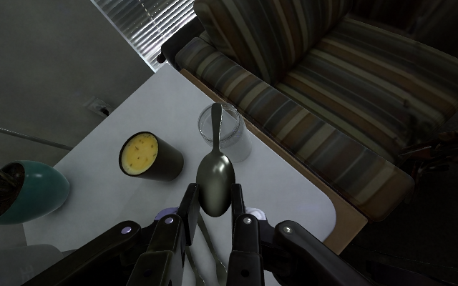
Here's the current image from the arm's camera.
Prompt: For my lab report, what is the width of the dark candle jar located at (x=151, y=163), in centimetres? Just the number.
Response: 8.8

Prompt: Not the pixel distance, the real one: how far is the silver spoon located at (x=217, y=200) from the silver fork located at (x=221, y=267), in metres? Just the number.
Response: 0.256

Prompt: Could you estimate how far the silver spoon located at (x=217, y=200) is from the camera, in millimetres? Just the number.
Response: 124

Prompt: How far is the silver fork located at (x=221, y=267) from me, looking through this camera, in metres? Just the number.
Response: 0.308

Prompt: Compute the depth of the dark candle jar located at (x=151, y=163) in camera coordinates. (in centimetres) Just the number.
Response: 32.0

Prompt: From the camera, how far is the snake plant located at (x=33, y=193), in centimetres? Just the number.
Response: 37.8

